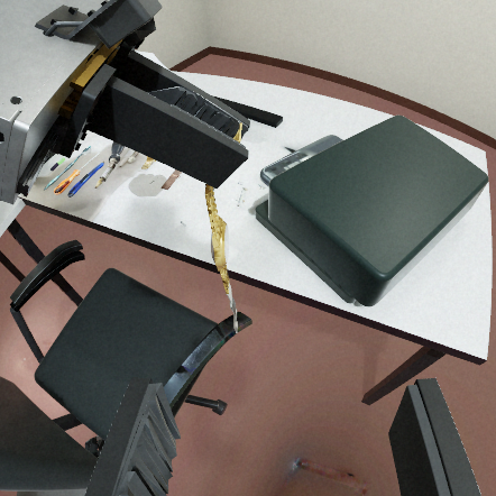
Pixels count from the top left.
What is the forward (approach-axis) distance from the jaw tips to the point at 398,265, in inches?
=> 14.6 in
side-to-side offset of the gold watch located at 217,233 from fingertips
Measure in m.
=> left: 0.048 m
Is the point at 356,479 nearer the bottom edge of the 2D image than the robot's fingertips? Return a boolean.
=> true
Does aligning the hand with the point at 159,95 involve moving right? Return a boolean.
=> false
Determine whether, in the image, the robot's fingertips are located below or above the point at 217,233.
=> below
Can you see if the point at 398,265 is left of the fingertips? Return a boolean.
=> false
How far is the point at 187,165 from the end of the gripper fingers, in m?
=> 0.129 m
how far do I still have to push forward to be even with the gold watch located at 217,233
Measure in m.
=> 0.155 m
